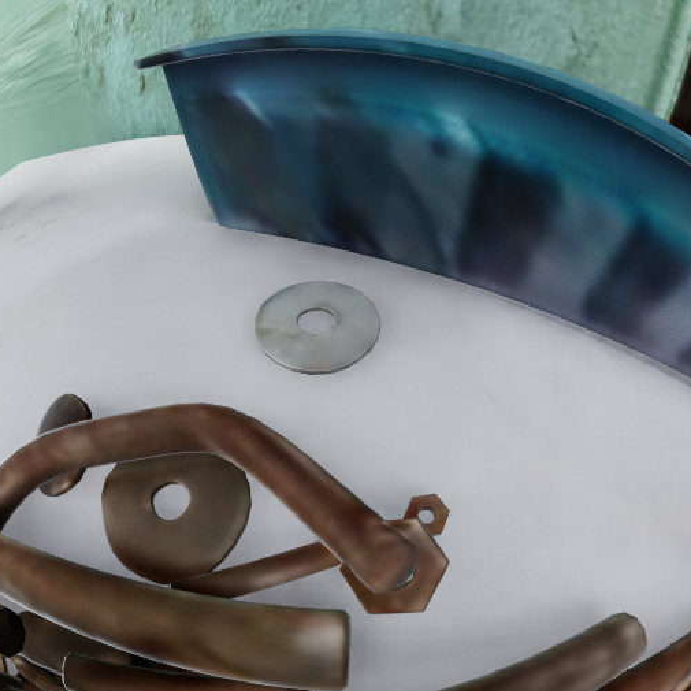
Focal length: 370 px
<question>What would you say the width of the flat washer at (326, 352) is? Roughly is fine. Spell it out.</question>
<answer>Three centimetres</answer>
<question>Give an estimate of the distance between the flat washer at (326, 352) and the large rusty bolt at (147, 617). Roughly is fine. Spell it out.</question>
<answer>Six centimetres</answer>
